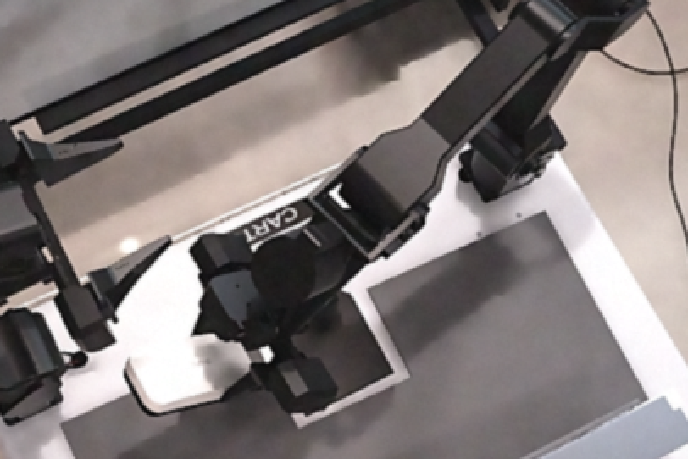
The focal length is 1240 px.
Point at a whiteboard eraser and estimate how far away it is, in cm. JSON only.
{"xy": [175, 371], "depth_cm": 110.4}
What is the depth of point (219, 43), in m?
1.740
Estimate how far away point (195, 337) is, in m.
1.140
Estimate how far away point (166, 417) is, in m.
1.287
